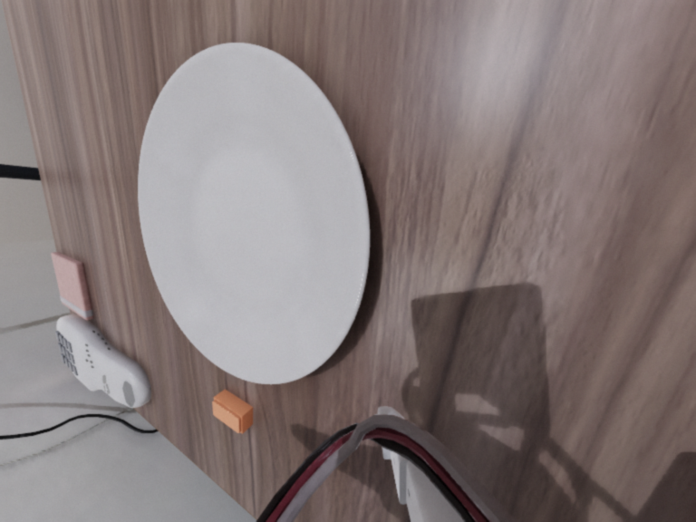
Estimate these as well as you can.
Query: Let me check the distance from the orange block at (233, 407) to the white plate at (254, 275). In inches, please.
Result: 4.3
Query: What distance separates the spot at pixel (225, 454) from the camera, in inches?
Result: 8.2
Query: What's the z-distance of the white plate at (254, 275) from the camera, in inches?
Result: 5.6
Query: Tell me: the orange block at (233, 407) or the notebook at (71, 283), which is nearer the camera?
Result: orange block
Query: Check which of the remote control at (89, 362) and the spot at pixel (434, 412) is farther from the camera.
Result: remote control at (89, 362)
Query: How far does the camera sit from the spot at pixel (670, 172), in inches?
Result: 2.6
